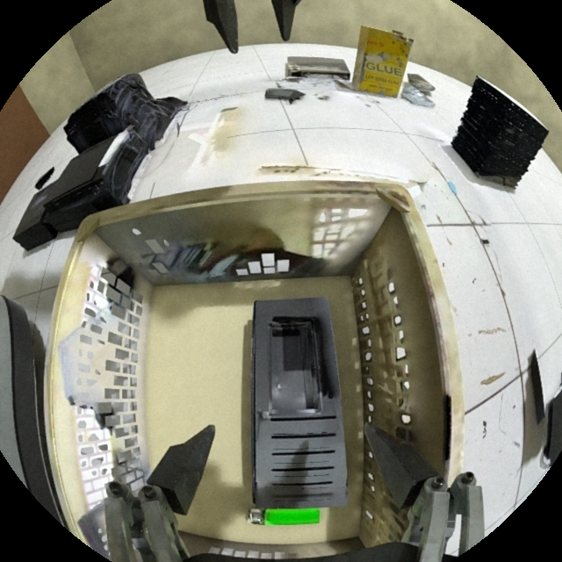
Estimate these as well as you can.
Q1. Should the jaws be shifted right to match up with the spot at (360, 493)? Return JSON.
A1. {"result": true}

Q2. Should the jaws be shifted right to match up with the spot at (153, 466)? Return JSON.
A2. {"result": false}

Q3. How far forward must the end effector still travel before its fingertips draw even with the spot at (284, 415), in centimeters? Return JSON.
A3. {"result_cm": 6}

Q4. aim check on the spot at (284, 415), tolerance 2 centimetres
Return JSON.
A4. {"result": false}

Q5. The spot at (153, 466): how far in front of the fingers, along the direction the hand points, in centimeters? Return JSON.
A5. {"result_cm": 7}

